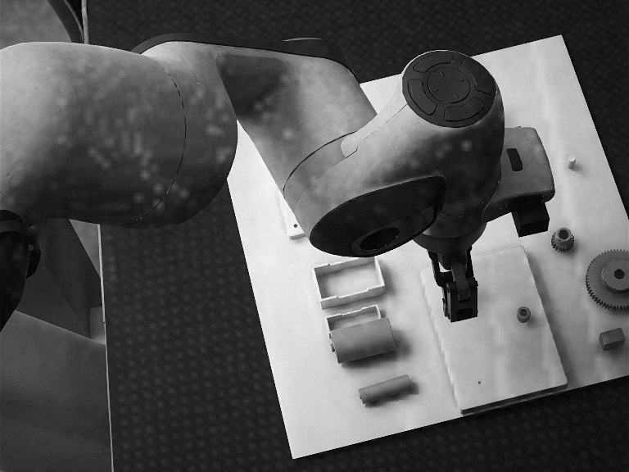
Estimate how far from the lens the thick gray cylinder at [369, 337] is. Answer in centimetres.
143 centimeters

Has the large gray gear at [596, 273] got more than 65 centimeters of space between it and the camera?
yes

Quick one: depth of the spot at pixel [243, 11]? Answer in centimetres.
164 centimeters

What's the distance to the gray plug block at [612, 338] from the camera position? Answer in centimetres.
141 centimeters

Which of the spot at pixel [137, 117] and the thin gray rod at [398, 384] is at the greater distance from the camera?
the thin gray rod at [398, 384]

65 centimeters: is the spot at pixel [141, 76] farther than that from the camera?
yes

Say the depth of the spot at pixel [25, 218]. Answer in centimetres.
87 centimeters

